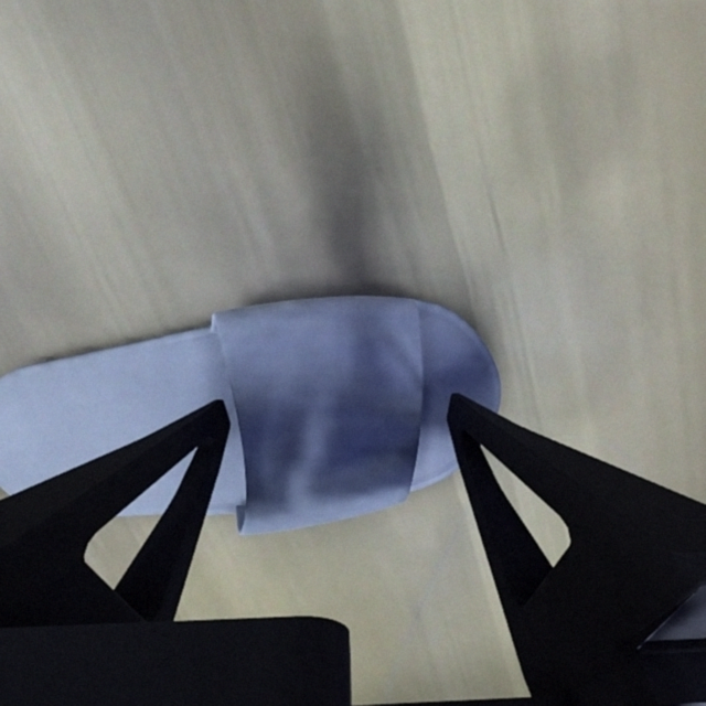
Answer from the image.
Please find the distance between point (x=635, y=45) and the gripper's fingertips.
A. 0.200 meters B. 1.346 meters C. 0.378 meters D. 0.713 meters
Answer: A
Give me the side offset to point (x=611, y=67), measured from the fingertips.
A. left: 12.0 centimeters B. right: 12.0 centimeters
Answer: B
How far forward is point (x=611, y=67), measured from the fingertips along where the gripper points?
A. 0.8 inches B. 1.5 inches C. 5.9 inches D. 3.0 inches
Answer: D
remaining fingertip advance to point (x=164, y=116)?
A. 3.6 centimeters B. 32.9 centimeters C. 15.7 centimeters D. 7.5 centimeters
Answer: D
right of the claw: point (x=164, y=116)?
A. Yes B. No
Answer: B
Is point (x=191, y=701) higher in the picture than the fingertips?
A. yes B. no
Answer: B
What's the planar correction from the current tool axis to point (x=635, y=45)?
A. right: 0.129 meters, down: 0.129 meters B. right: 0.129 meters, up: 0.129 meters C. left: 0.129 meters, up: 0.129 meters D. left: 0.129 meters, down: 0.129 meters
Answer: B
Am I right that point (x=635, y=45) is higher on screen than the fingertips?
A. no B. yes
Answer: B
